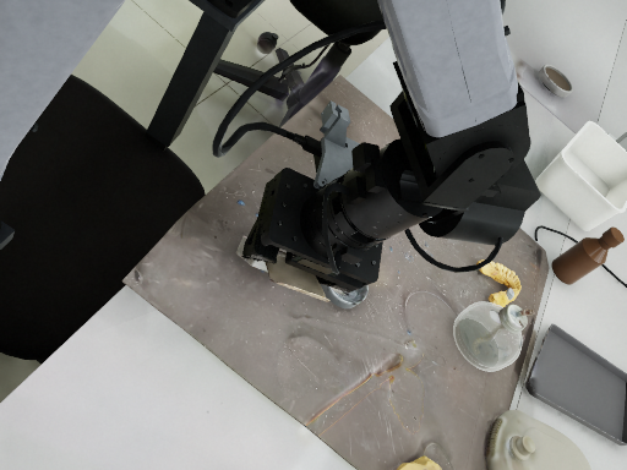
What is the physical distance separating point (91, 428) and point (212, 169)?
4.447 feet

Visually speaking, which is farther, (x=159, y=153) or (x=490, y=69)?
(x=159, y=153)

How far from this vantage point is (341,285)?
54.9 centimetres

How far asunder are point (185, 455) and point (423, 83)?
1.059ft

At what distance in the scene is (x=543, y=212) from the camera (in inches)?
37.68

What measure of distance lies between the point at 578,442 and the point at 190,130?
4.491 ft

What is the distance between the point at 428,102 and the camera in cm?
35.0

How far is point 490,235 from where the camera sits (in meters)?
0.49

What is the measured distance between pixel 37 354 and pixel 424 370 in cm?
47.8

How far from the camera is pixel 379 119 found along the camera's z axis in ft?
2.88

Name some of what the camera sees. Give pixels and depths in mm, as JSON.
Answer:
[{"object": "glass alcohol lamp", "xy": [483, 333], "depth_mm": 679}, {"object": "brown bottle", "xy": [583, 262], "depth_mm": 848}, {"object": "white container", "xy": [581, 167], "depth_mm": 1095}, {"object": "dark tray", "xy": [581, 397], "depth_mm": 757}, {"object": "yellow dental model", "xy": [512, 289], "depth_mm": 781}]

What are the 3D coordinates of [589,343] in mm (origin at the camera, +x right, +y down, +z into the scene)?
(343, 135, 833)

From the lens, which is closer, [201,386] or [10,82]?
[10,82]

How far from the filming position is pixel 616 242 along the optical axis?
0.82 metres

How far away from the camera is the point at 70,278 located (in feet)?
2.87

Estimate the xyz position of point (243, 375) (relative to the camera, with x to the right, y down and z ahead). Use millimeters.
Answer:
(-58, 116, 556)

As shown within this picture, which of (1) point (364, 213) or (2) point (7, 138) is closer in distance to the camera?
(2) point (7, 138)

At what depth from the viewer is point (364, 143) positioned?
434 mm
